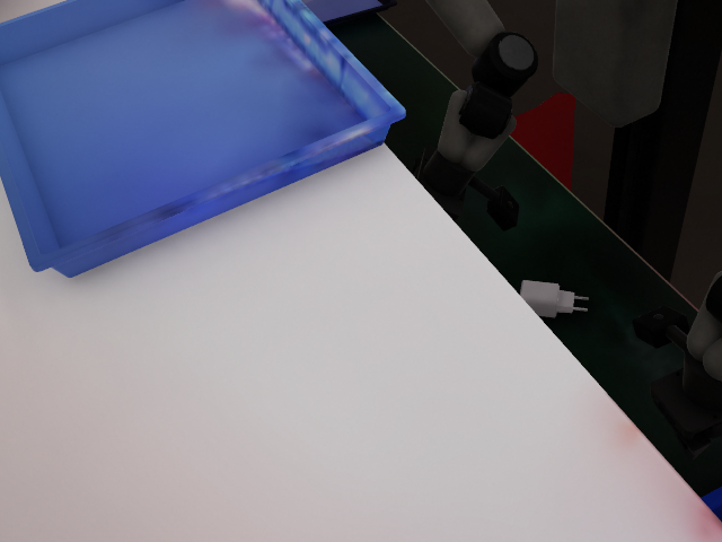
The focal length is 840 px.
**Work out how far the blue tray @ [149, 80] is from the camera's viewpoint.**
0.787 metres.

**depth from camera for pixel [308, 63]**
0.776 metres.

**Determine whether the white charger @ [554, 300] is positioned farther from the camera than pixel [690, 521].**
Yes.

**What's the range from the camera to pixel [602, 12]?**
1.130 metres.

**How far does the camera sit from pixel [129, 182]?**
0.692 metres.

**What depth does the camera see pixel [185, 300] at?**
0.604 metres.

